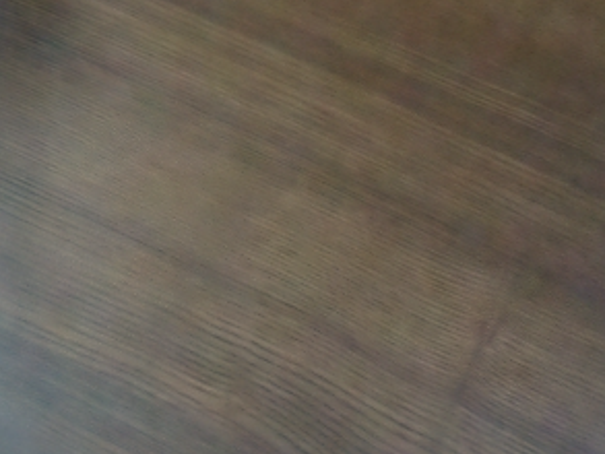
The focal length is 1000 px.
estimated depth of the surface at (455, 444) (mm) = 375
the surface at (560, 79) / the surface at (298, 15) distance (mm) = 109
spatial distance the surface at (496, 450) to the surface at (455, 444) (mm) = 15
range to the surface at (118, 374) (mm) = 369
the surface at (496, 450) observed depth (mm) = 376
